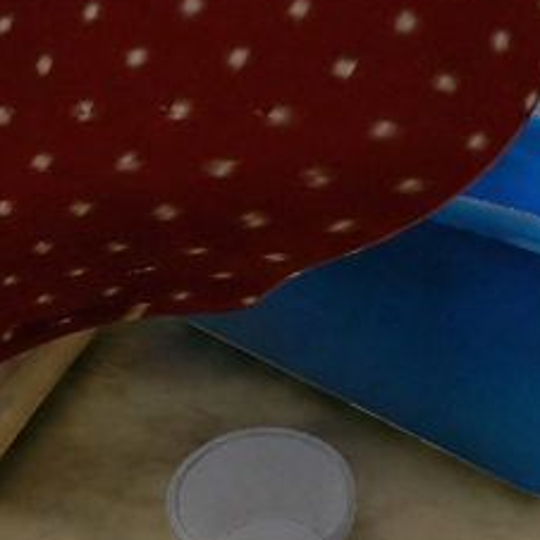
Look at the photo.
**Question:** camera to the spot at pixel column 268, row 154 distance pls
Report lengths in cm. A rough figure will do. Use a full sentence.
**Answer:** Seen from the camera, the spot at pixel column 268, row 154 lies at a depth of 9 cm.

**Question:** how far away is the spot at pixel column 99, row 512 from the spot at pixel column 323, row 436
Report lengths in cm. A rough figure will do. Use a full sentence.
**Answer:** distance from the spot at pixel column 323, row 436 to the spot at pixel column 99, row 512 is roughly 12 cm

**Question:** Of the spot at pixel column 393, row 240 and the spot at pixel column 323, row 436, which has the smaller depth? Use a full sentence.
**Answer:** Of the spot at pixel column 393, row 240 and the spot at pixel column 323, row 436, the lower depth value goes to the spot at pixel column 393, row 240.

